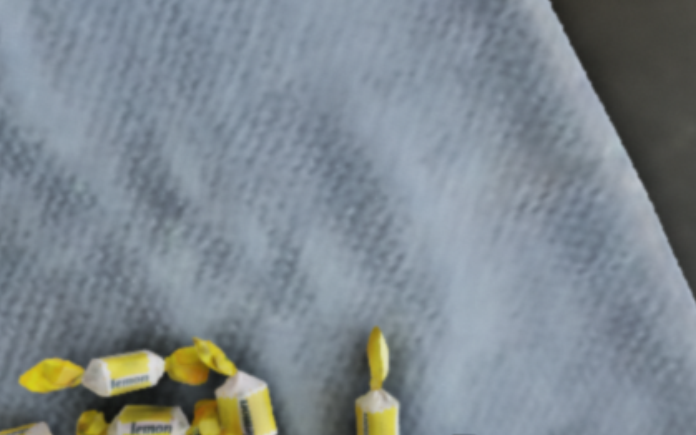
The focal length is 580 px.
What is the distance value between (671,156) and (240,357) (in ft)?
0.534

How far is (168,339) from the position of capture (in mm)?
192

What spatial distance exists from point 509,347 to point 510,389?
1.5 centimetres

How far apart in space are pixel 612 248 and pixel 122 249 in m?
0.162

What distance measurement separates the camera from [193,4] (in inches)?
7.69

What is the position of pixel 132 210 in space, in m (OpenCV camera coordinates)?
(-0.071, -0.002, 0.193)

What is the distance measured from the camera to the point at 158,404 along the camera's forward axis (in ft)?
0.625

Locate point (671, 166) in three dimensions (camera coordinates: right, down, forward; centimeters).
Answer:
(11.1, -1.6, 20.7)

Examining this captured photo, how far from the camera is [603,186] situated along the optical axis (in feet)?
0.636

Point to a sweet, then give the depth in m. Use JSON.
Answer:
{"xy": [372, 432], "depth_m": 0.179}

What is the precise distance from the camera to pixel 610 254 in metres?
0.195

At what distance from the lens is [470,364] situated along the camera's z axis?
195 millimetres

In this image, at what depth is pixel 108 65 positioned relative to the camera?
0.195 metres

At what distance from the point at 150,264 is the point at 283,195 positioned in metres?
0.050

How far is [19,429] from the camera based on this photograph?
18.4 centimetres
